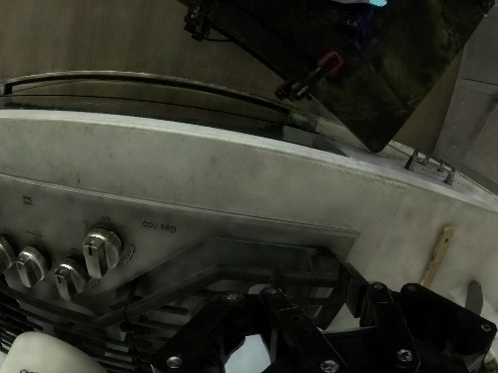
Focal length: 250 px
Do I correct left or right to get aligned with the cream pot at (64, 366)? left
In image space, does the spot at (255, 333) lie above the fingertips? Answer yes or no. no
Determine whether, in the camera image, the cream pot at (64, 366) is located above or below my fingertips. below
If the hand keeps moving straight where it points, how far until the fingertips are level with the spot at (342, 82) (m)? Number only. 0.237
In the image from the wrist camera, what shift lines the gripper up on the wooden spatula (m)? right: 0.232, down: 0.101
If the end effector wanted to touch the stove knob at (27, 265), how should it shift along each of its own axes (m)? left: 0.301, down: 0.027, forward: 0.025
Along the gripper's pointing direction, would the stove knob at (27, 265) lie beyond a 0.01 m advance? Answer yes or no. yes
